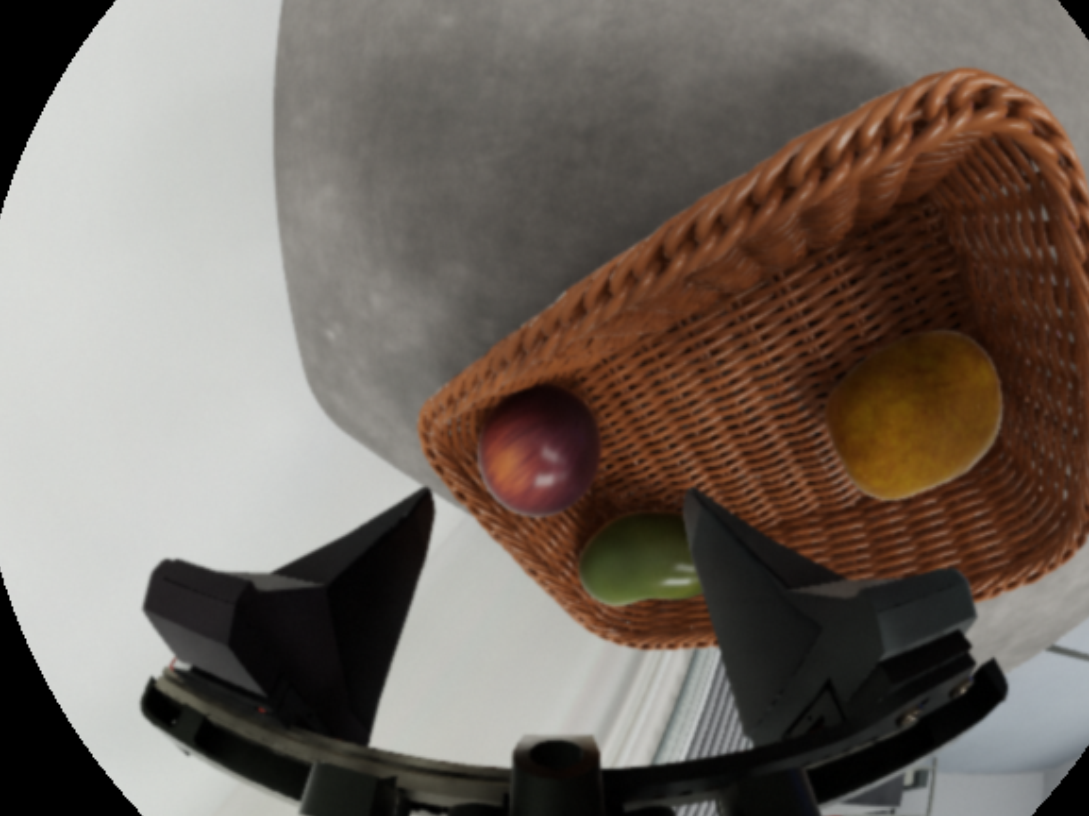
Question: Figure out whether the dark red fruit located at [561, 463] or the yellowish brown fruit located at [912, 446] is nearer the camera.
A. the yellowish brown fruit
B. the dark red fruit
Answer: A

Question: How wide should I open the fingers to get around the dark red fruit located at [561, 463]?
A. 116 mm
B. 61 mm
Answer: B

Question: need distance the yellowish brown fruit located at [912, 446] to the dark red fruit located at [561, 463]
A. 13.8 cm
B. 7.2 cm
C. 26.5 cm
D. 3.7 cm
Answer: A

